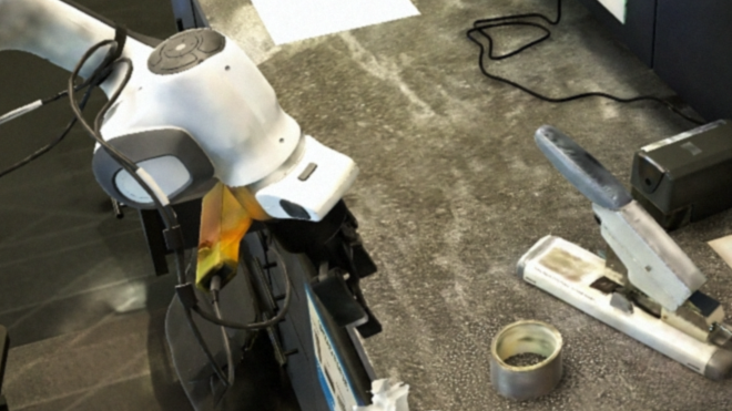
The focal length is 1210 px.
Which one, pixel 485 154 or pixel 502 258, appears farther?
pixel 485 154

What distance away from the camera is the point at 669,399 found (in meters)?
1.365

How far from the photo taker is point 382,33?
209.7cm

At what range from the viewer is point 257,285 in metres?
2.627

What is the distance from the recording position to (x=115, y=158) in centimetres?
95.5

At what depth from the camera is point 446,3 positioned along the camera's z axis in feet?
7.102

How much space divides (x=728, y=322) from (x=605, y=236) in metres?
0.188

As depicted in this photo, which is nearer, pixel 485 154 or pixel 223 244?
pixel 223 244

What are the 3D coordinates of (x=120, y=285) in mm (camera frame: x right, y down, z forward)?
(-604, 196, 2969)

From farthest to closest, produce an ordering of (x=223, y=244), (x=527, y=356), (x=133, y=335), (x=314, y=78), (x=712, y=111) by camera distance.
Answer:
1. (x=133, y=335)
2. (x=314, y=78)
3. (x=712, y=111)
4. (x=527, y=356)
5. (x=223, y=244)

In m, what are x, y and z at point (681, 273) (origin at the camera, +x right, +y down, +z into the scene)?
(0.360, 0.077, 1.373)

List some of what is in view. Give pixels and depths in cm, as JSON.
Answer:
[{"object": "black power cord", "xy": [502, 57], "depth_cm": 198.9}, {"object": "heavy duty stapler", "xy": [646, 297], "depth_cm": 143.8}, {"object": "electric pencil sharpener", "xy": [729, 156], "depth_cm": 156.9}, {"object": "hollow cylinder", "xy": [524, 338], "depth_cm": 142.7}]

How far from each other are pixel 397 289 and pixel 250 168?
0.519 m

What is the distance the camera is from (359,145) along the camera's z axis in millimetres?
1826

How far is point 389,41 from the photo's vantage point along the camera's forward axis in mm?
2073

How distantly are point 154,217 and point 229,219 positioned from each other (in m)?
0.728

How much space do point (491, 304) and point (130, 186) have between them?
0.590 metres

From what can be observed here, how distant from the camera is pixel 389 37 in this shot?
2085mm
